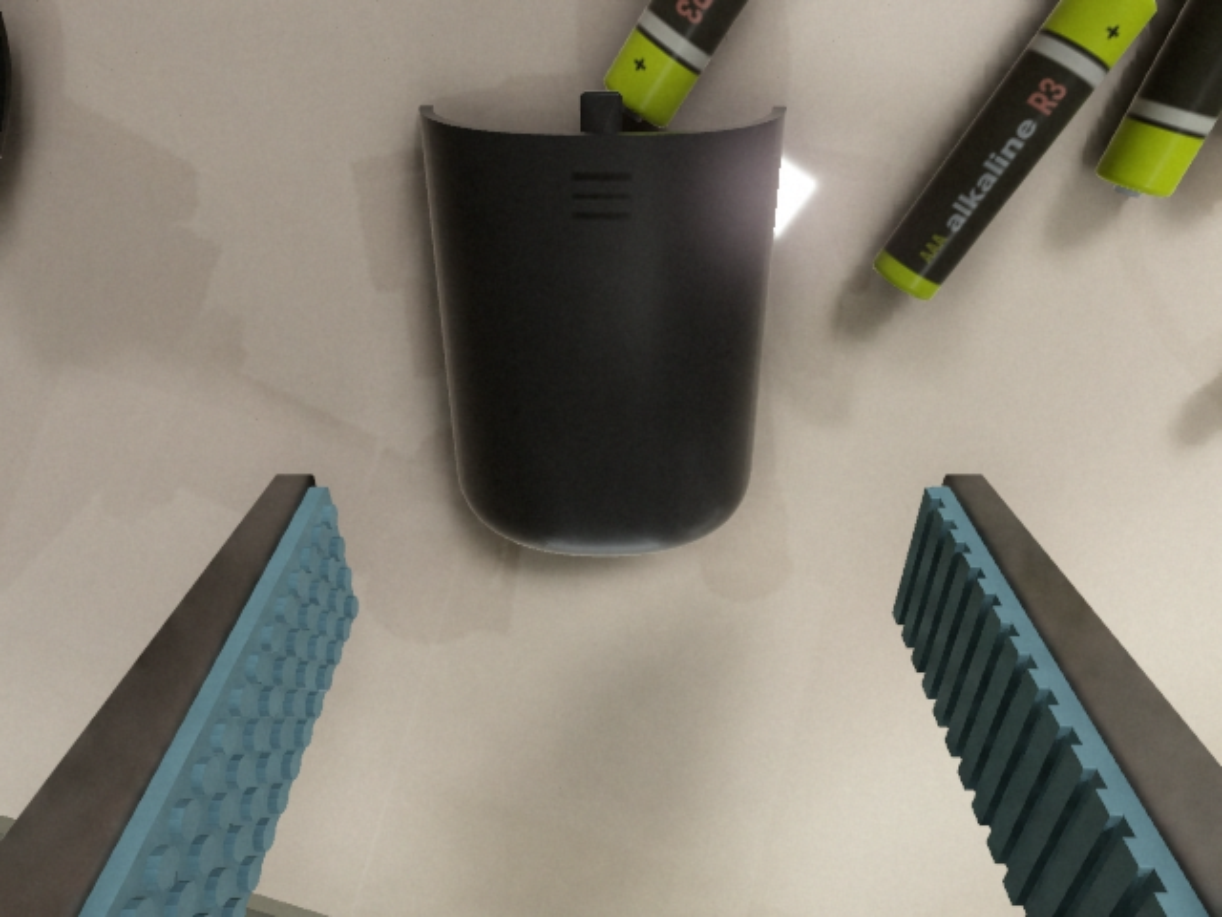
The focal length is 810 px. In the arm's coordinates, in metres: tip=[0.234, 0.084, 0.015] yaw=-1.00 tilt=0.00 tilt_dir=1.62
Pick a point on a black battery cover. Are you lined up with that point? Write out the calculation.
Black battery cover: pixel (640, 350)
Spot straight below the gripper: (626, 478)
Offset right in the picture ≈ 0.002 m
Offset up in the picture ≈ 0.021 m
Picture right, in the arm's axes = (cos(yaw), sin(yaw)) = (cos(-1.00), sin(-1.00)) = (0.540, -0.841)
Picture up, in the arm's axes = (-sin(yaw), cos(yaw)) = (0.841, 0.540)
Move = offset right × picture right + offset up × picture up = 0.002 × (0.540, -0.841) + 0.021 × (0.841, 0.540) = (0.019, 0.010) m
Target = tip + move = (0.234, 0.084) + (0.019, 0.010) = (0.253, 0.094) m
Length of the move = √(0.019² + 0.010²) = 0.021 m
Lined up (within 0.02 m)? 0.021 ≥ 0.02, so no
